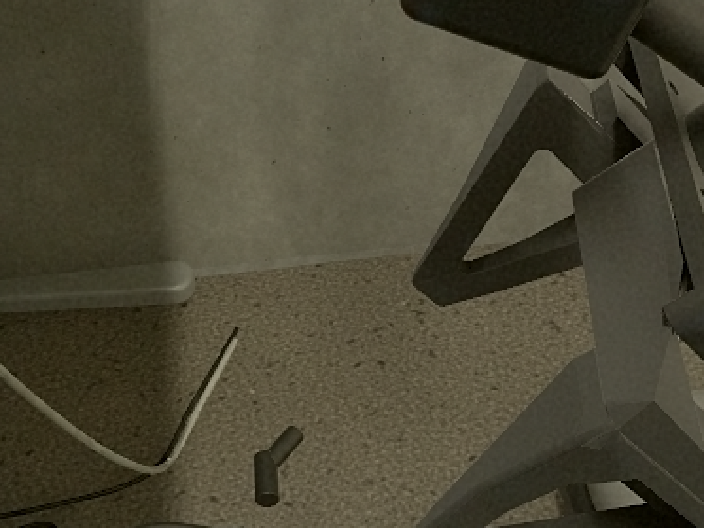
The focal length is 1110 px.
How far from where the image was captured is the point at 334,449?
137.4cm

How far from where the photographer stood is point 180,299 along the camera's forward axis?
5.134 ft

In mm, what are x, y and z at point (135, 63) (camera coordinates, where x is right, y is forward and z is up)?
(-266, 1380, 247)

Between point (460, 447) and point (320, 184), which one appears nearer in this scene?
point (460, 447)

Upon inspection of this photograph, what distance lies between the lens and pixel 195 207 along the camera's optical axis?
5.037ft

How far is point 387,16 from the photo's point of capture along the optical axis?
1.38 metres

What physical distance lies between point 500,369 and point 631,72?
1206mm

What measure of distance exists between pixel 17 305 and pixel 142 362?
206mm

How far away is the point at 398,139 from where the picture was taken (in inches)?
59.25

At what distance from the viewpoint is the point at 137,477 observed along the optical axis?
4.411 feet

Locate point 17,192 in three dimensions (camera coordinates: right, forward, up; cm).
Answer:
(-44.0, 148.1, 9.5)

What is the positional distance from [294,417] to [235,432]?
7.7 cm

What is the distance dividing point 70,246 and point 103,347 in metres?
0.15

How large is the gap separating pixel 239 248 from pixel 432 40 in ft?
1.36

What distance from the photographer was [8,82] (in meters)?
1.38

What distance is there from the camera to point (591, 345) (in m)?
1.49

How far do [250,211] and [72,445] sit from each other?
0.40 meters

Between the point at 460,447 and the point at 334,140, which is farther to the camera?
the point at 334,140

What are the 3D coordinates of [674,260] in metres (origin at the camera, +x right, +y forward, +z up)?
(0.063, 0.212, 0.001)

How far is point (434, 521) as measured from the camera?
251 mm
